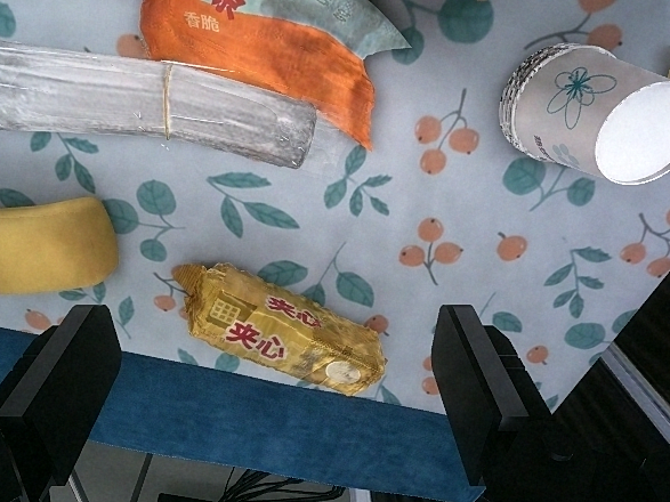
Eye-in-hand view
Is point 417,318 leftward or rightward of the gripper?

right

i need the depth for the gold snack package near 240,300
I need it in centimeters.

35 cm

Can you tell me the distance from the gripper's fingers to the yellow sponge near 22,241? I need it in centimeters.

29 cm

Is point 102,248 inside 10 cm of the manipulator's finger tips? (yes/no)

no

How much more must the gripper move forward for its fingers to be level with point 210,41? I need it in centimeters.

21 cm

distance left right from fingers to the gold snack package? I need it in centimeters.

left by 4 cm

